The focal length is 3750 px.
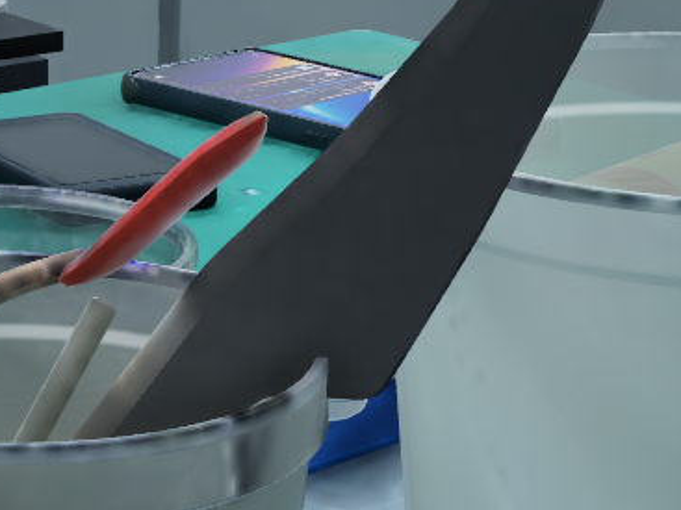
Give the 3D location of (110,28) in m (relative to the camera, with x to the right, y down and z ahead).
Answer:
(-0.187, -0.184, 3.047)

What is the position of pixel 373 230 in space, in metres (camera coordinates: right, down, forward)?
(0.007, -0.005, 0.810)

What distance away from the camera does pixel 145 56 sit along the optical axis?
3.077 metres

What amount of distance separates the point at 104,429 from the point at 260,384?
3.5 centimetres

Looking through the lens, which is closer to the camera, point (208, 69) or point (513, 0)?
point (513, 0)

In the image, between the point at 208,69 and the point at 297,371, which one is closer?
the point at 297,371

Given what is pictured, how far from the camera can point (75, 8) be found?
302.0cm

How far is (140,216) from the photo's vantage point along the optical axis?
0.857 metres

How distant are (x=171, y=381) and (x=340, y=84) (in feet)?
2.180

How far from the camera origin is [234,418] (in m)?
0.775

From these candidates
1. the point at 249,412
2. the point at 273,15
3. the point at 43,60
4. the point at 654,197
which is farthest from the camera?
the point at 273,15

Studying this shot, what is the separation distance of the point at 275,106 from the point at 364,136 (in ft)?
2.056

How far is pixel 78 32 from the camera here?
9.934 feet

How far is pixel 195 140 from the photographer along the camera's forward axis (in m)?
1.426

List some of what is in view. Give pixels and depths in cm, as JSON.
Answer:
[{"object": "red utensil", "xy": [175, 193], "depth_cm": 85.5}]

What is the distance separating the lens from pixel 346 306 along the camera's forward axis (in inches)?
32.01

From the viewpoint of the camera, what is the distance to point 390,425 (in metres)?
1.156

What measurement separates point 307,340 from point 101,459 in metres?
0.073
